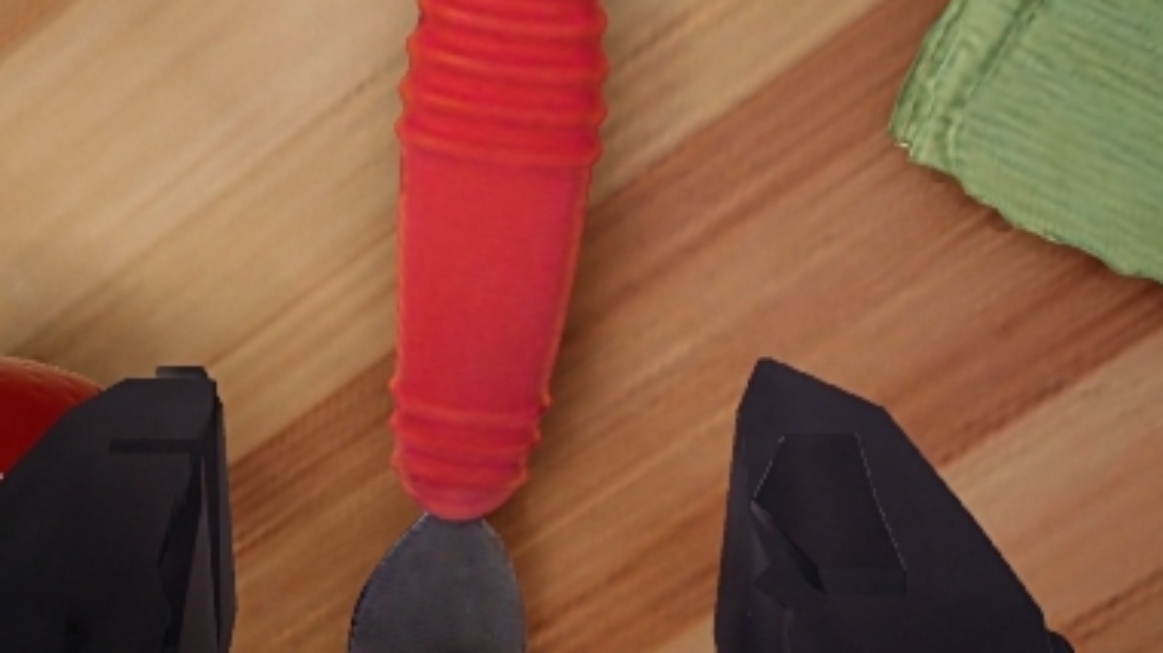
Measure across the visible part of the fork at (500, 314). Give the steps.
Physical size ≈ 2.0 cm
Endpoints: (397, 304), (564, 321)
Size in pixels = √((564 - 397)² + (321 - 304)²) = 168 px
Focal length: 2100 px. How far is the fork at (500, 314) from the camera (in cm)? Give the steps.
Distance = focal length · physical size / size in pixels = 2100 · 2.0 / 168 = 25.0 cm
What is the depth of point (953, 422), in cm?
27.6
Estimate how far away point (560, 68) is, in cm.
23.8
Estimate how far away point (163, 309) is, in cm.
26.7
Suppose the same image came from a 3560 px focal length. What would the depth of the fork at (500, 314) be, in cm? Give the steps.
Distance = focal length · physical size / size in pixels = 3560 · 2.0 / 168 = 42.4 cm
